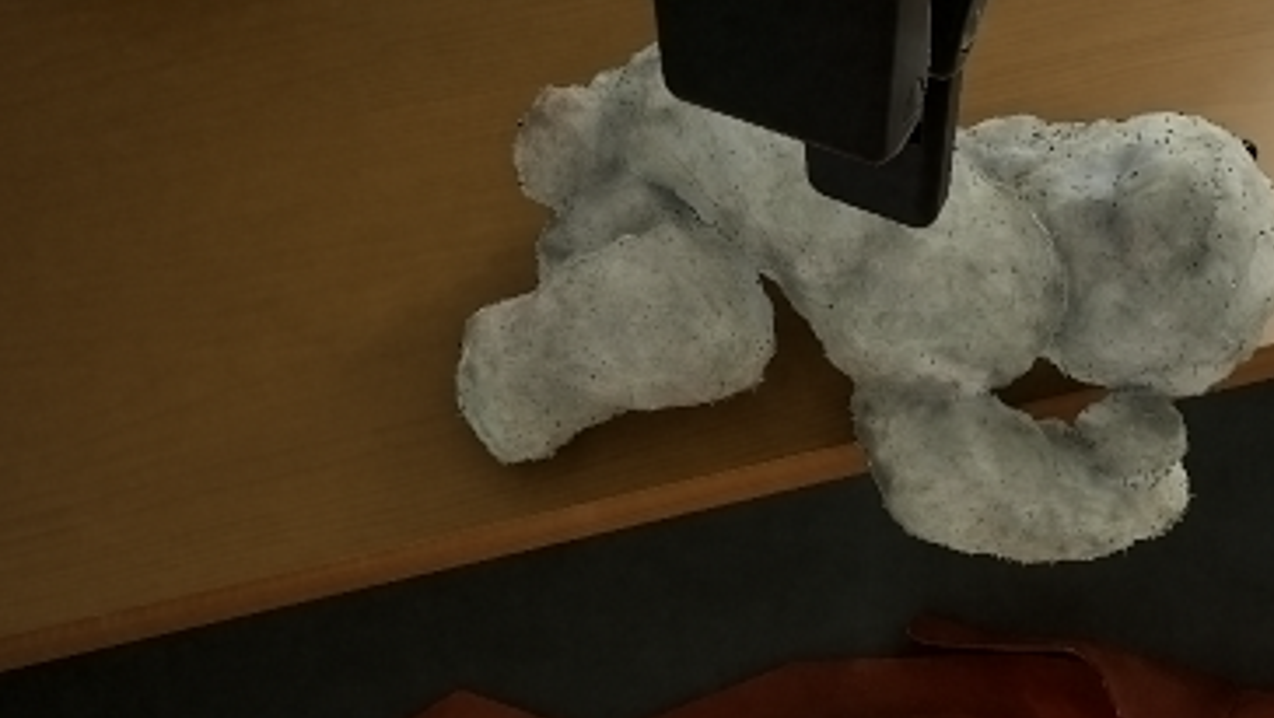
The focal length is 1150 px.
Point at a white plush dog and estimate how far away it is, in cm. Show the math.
Pixel: (652, 190)
Opposite edges: (543, 230), (1235, 365)
Size in the image = sqrt((1235 - 543)**2 + (365 - 230)**2) = 705 px
True size ~ 15.9 cm
Distance = focal length * true size / size in the image = 1150 * 15.9 / 705 = 25.9 cm
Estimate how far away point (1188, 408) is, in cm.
53.1
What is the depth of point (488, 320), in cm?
27.2
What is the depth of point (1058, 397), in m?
0.296
